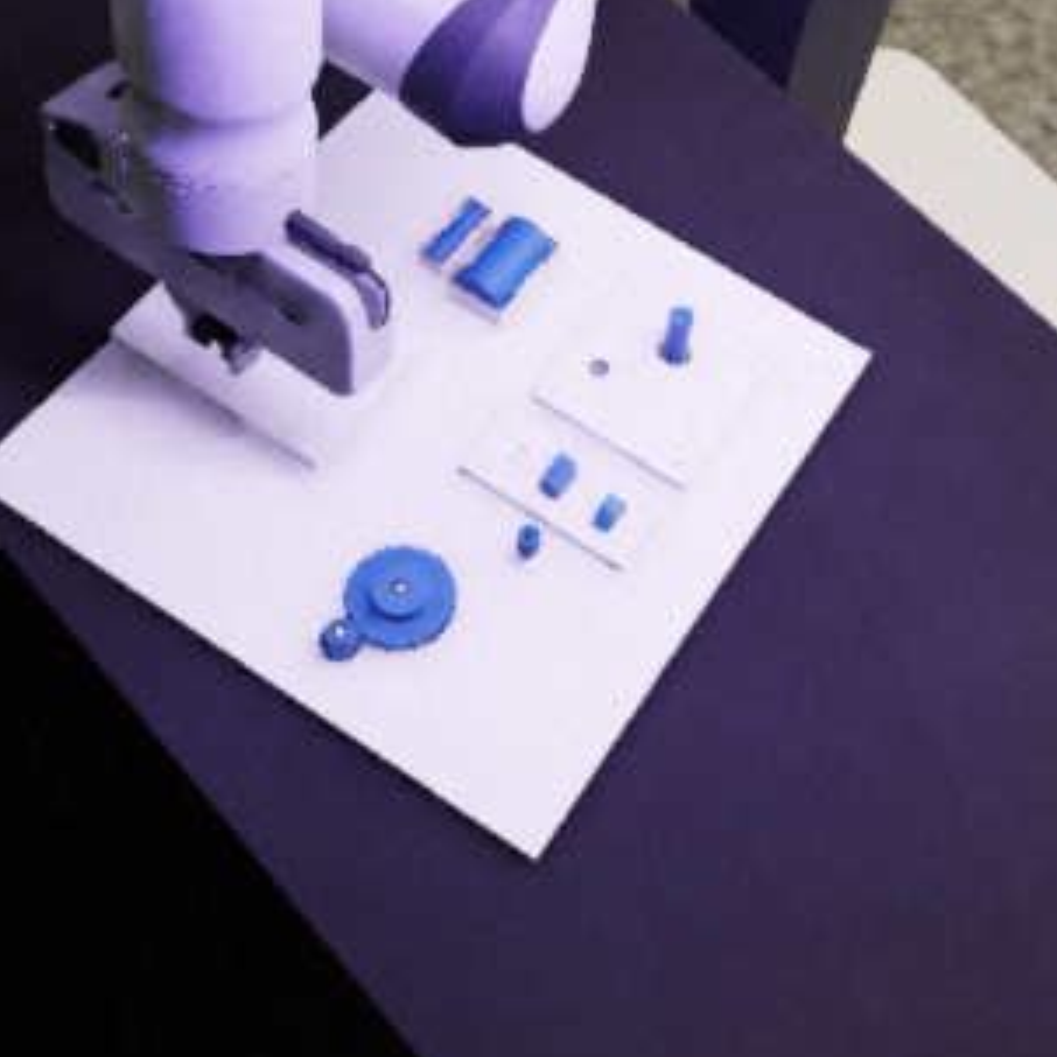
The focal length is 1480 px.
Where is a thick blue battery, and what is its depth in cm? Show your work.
Pixel: (523, 239)
Endpoints: (476, 295), (538, 227)
Size in the image = sqrt((538 - 476)**2 + (295 - 227)**2) = 92 px
Real size ~ 6.1 cm
Distance = focal length * real size / size in the image = 1480 * 6.1 / 92 = 98.1 cm
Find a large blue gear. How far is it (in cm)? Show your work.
Pixel: (397, 617)
Endpoints: (360, 638), (440, 558)
Size in the image = sqrt((440 - 360)**2 + (638 - 558)**2) = 113 px
Real size ~ 6.2 cm
Distance = focal length * real size / size in the image = 1480 * 6.2 / 113 = 81.2 cm
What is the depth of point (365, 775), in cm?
78.6
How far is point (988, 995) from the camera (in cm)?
77.8
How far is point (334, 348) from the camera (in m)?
0.737
